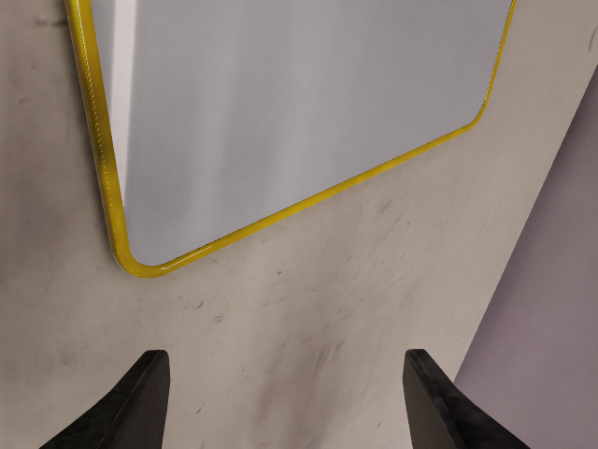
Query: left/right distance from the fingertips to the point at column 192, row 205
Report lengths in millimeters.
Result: left by 42 mm
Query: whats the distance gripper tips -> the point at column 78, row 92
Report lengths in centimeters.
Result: 12.0 cm
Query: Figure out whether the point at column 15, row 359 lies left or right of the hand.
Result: left
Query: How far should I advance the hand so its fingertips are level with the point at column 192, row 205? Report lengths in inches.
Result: 2.3 in
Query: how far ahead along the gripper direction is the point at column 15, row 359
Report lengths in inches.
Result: 0.8 in
